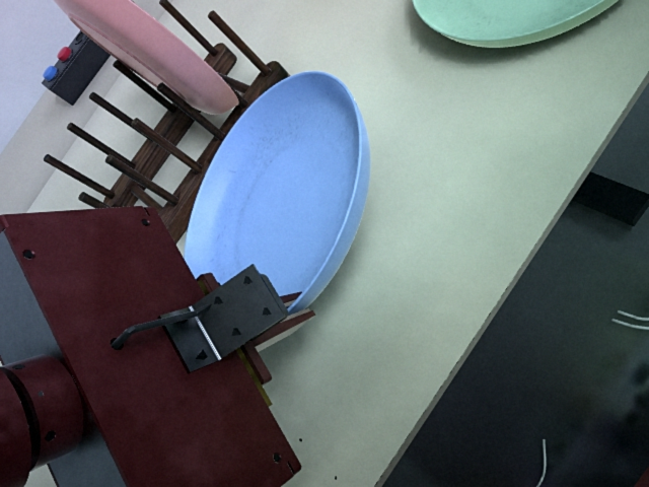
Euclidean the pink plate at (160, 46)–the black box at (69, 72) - 42.7 cm
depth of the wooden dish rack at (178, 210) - 50.3 cm
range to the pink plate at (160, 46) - 40.4 cm
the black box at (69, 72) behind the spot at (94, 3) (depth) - 35.9 cm
